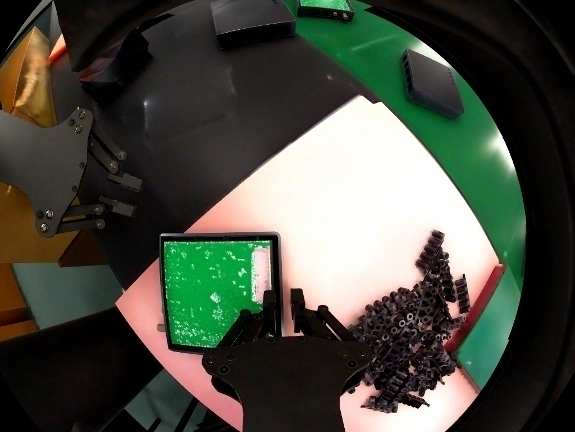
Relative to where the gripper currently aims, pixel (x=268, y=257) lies 11 mm left and 18 mm up.
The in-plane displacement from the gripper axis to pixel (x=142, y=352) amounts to 182 mm left and 123 mm down.
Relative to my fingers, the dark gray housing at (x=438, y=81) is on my right.
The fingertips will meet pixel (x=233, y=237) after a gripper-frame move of 44 mm left, 24 mm up and 53 mm forward.
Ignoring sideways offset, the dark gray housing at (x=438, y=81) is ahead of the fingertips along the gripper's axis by 188 mm.
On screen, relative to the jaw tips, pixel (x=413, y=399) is lower.
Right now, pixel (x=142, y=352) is 220 mm from the gripper tips.
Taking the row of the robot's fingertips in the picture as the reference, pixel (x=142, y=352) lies below it.
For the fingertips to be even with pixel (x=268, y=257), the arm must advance 26 mm.
